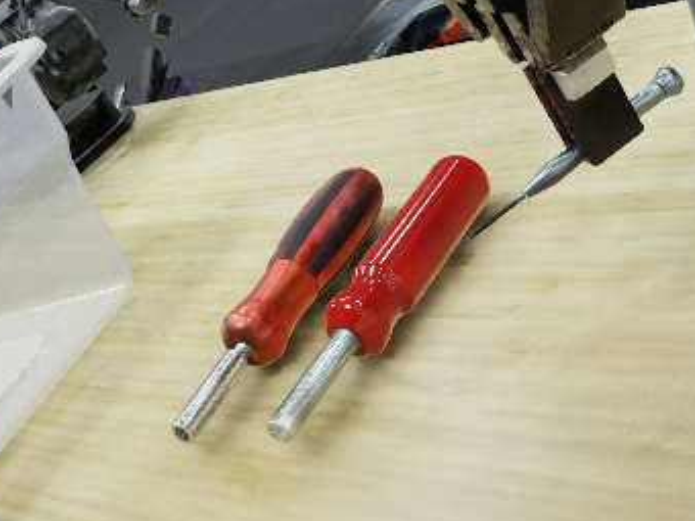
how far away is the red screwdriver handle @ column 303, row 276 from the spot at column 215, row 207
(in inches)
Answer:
roughly 8.4 in
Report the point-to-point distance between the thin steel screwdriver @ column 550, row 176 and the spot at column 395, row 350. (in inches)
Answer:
roughly 5.0 in
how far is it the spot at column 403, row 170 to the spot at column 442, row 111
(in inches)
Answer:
roughly 2.1 in
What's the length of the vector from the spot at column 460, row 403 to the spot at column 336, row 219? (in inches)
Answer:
roughly 6.2 in
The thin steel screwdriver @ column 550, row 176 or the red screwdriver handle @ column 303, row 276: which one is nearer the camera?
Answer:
the thin steel screwdriver
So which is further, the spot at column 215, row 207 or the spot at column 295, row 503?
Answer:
the spot at column 215, row 207
